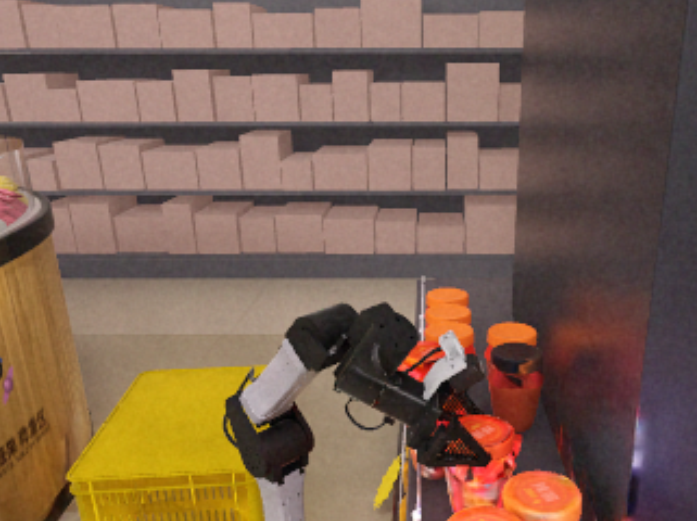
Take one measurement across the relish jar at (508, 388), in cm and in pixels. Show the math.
Real size ≈ 8.5 cm
Edge pixels: (489, 388), (542, 388)
Size in the image = 542 - 489 = 53 px
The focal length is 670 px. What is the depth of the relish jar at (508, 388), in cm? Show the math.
Distance from the camera = focal length * real size / size in the image = 670 * 8.5 / 53 = 107.5 cm
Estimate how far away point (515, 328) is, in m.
1.183
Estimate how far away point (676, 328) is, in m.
0.622
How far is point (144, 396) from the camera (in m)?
1.620
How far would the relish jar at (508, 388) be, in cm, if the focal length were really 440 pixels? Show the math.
Distance from the camera = focal length * real size / size in the image = 440 * 8.5 / 53 = 70.6 cm
